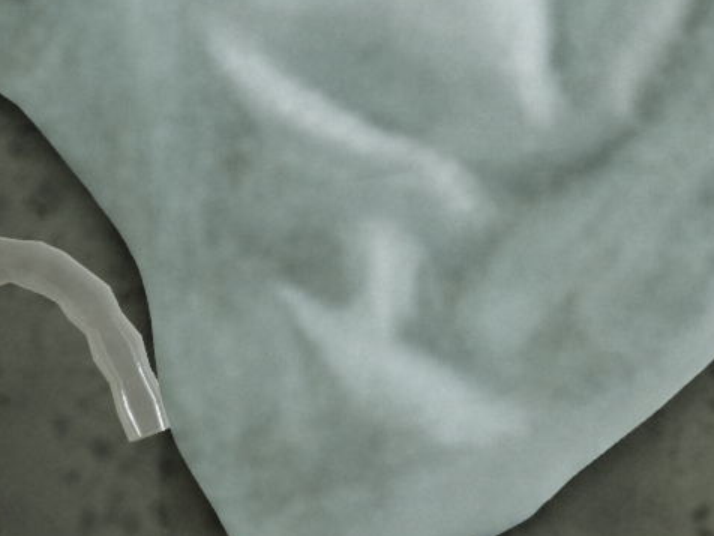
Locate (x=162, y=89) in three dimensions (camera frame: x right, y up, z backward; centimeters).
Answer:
(-2.8, 2.6, -16.6)

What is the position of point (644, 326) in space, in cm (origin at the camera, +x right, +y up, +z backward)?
(4.5, -0.9, -17.7)

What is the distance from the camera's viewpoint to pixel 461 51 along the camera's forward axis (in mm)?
164

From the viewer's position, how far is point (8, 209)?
206 millimetres

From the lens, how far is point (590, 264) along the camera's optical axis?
17.8 cm

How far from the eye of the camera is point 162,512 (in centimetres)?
20.6

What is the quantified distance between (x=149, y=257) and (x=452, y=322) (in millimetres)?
51

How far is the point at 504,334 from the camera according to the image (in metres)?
0.183

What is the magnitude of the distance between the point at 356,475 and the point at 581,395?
37 millimetres

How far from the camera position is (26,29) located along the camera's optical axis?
180 mm

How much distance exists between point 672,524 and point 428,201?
0.075 metres

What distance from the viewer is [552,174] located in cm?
18.3

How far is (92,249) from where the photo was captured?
20.6 cm

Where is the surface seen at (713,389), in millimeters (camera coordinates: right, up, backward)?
(63, -21, -203)

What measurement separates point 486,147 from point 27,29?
7.5cm

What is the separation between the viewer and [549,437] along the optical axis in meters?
0.185
